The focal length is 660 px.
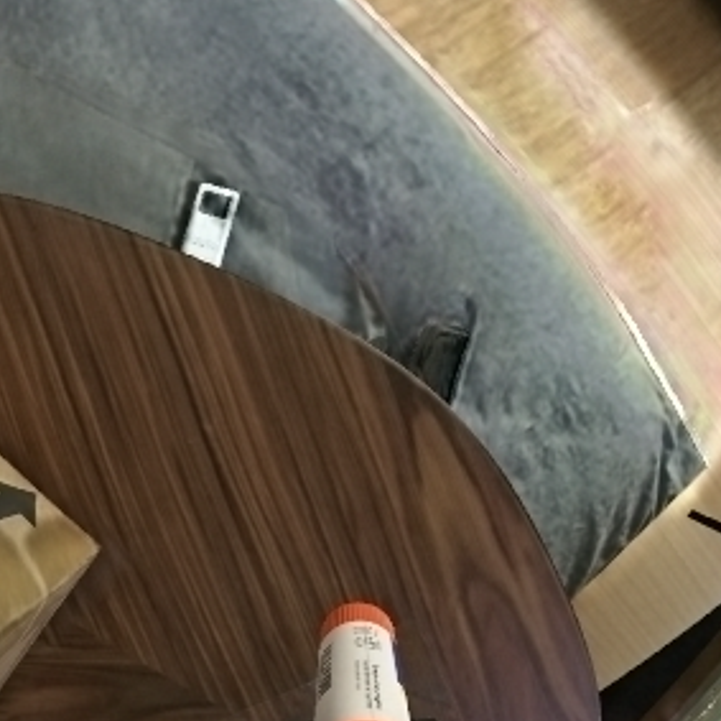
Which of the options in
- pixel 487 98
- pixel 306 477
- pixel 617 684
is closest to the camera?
pixel 306 477

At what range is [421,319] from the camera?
30.66 inches

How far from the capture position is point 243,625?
272 millimetres

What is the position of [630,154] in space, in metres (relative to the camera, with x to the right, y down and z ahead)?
(0.600, -0.457, 1.330)

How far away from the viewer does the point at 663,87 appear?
1.333 m

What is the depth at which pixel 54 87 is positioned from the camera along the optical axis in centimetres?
76.1

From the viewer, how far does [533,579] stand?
0.910 ft

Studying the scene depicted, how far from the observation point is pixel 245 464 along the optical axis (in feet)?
0.887

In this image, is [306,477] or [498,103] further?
[498,103]

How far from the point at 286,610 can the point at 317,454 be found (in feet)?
0.233

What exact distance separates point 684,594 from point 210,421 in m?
1.456

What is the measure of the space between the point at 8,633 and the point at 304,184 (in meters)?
0.668

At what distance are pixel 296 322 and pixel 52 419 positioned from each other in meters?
0.116

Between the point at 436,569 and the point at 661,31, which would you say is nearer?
the point at 436,569

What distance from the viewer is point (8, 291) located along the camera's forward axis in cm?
26.4

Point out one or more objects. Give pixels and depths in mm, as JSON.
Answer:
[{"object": "small white block", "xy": [207, 240], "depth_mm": 737}, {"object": "glue stick", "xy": [345, 686], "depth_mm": 164}]

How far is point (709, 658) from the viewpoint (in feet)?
1.812

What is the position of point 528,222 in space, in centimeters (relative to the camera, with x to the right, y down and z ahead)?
(21.3, -17.4, 80.3)
